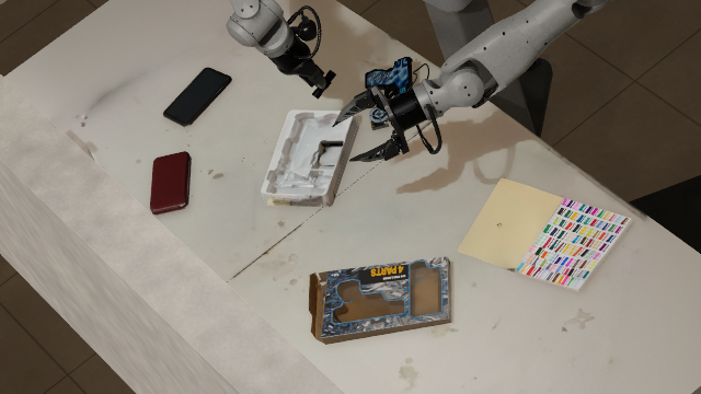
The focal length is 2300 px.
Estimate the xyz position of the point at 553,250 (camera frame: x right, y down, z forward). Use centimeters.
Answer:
(39.9, 10.4, 452.3)

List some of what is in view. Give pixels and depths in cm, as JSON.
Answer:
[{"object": "black smartphone", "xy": [204, 94], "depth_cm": 506.3}, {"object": "open booklet", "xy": [563, 258], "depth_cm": 450.3}, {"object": "toy gun box", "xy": [343, 303], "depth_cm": 458.6}, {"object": "dark red case", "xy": [177, 185], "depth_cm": 488.7}, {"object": "white tray", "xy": [307, 140], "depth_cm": 488.8}]

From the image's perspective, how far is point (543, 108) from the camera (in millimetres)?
5763

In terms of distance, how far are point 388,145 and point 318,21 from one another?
0.31 metres

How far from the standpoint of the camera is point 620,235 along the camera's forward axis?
4508 millimetres

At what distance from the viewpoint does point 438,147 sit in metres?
4.45

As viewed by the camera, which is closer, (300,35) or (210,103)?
(300,35)

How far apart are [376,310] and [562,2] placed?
0.71m

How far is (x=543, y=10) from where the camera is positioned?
14.395 feet

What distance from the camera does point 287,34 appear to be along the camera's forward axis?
4588 mm

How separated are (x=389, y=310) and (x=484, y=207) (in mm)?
300

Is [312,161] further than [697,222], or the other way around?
[697,222]

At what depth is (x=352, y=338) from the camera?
4517 millimetres

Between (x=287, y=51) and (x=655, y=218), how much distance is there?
1236 mm

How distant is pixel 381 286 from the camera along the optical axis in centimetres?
455.2

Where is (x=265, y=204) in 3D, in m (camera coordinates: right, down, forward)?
(-0.177, 0.015, 4.812)

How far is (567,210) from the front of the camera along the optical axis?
4.58 metres

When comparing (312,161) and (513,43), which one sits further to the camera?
(312,161)
